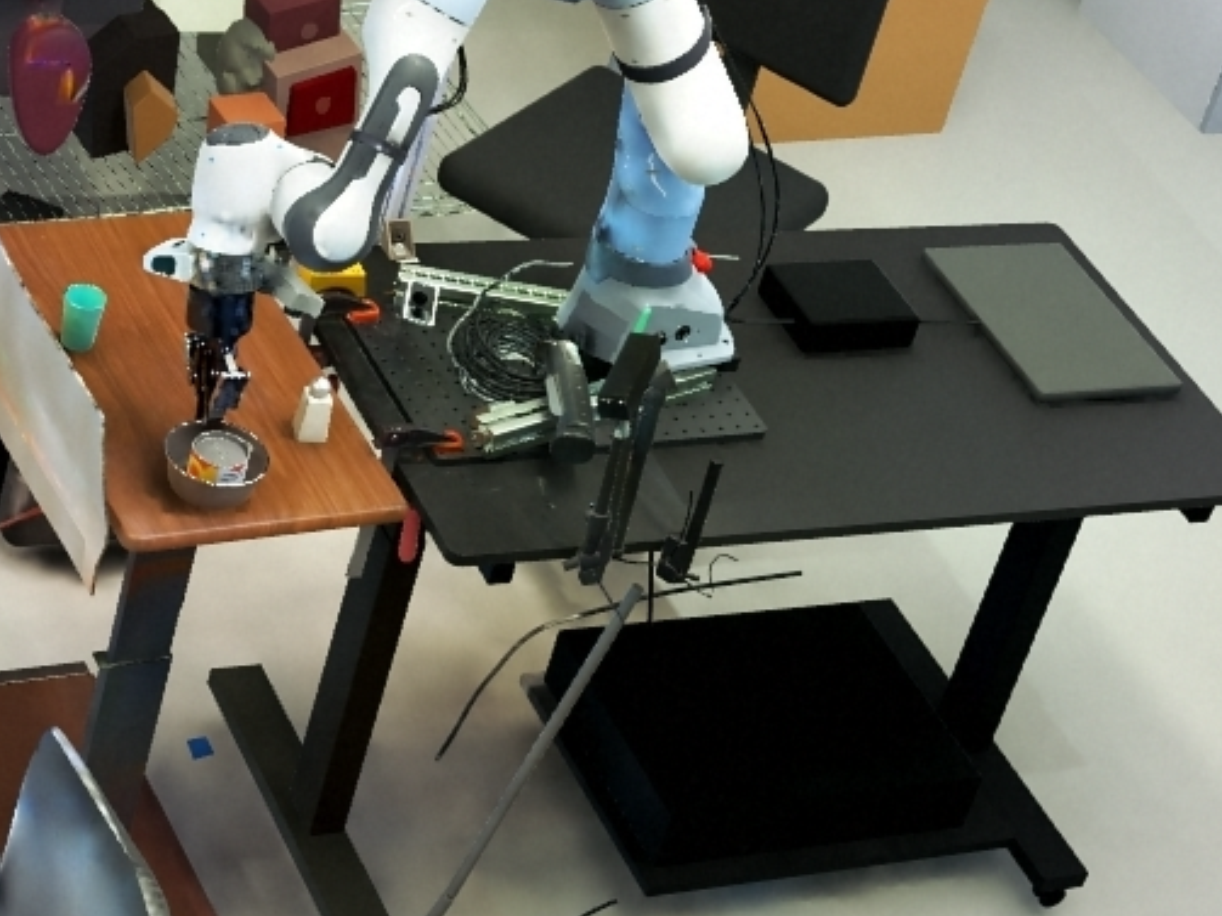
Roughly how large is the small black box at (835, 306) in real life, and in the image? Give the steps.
Actual size ≈ 18.9 cm
Opposite edges: (765, 306), (910, 306)
Size in pixels = 910 − 765 = 145 px
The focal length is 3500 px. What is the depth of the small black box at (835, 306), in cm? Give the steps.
Distance from the camera = focal length × actual size / size in pixels = 3500 × 18.9 / 145 = 456.2 cm
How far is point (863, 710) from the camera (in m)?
4.921
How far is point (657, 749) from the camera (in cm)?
474.0
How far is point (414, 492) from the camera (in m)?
4.047
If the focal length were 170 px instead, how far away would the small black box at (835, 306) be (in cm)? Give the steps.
Distance from the camera = focal length × actual size / size in pixels = 170 × 18.9 / 145 = 22.2 cm
